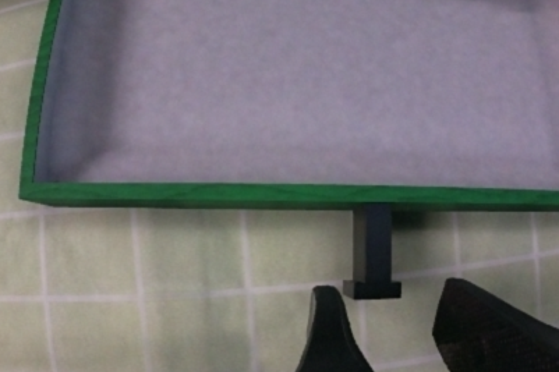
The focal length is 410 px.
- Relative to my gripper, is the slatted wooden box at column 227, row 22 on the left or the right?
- Left.
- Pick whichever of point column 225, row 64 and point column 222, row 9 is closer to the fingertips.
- Point column 225, row 64.
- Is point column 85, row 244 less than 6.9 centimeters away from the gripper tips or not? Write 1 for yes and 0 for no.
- 0
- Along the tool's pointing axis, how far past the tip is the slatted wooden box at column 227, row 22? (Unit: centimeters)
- 8.8 centimeters.
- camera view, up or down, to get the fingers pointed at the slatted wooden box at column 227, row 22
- Up.
